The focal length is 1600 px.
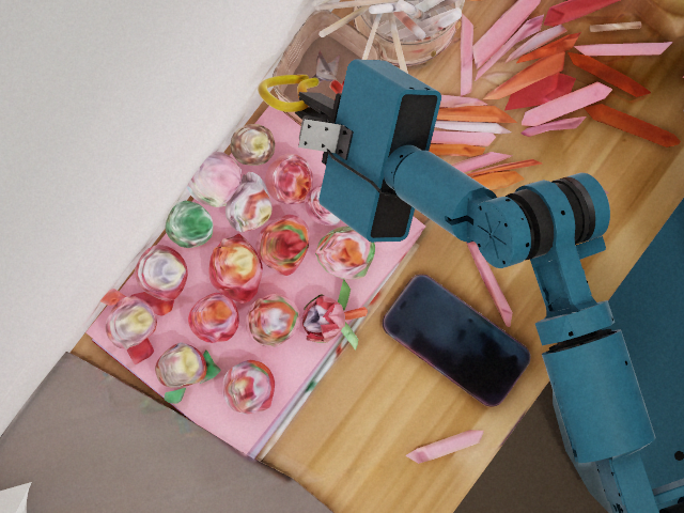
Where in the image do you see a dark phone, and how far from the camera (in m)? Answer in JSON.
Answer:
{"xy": [444, 321], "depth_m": 1.656}

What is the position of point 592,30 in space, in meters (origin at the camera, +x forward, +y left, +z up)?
(1.695, -0.266, 0.240)

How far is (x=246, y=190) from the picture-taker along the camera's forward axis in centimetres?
162.0

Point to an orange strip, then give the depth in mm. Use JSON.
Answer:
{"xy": [467, 151], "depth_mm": 1681}

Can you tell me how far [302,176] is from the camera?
1.628 m

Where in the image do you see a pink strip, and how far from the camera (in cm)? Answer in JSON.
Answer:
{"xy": [542, 113], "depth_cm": 168.6}

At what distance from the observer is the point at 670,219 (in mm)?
2138

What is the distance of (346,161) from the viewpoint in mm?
1427

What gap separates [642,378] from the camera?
2116 millimetres

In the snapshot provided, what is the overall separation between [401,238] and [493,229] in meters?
0.163

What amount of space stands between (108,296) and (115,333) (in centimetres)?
4.2

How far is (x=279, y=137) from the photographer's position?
1.672 metres

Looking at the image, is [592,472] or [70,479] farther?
[592,472]

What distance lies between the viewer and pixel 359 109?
1.408 m

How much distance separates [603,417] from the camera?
1.270 metres

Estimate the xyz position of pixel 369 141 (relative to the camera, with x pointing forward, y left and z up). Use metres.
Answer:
(1.397, -0.024, 0.100)

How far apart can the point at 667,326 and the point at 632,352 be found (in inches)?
2.31

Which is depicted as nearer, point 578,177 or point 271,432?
point 578,177

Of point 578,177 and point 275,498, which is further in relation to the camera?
point 275,498

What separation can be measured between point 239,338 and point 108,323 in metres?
0.137
